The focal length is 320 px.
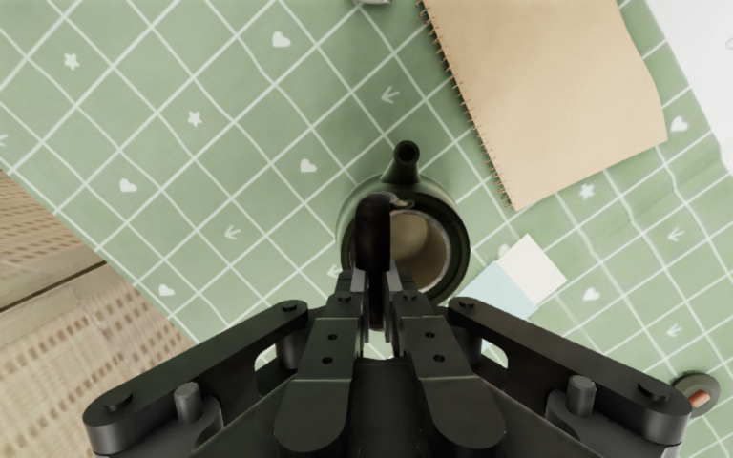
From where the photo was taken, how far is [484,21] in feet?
0.852

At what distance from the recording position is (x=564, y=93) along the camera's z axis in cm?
27.3

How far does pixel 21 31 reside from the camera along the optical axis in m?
0.261

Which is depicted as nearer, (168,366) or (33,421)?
(168,366)

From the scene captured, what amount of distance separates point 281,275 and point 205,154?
5.18 inches

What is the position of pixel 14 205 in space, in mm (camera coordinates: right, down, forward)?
(-602, -40, 546)

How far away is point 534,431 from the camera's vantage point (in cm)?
6.0

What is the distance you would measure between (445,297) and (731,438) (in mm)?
475

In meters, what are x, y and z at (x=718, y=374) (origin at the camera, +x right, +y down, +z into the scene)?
(0.394, 0.163, 0.357)

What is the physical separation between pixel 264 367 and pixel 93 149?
29.9 cm

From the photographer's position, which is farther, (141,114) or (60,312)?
(60,312)

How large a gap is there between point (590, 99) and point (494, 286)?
0.614ft

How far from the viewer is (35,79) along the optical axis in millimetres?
270

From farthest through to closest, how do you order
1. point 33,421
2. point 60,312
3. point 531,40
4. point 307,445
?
point 60,312 → point 33,421 → point 531,40 → point 307,445

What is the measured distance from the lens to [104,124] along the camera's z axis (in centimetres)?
27.9

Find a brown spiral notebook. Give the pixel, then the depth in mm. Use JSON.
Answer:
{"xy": [531, 109], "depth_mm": 276}

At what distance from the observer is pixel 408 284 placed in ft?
0.433

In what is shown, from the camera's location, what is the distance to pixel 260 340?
89mm
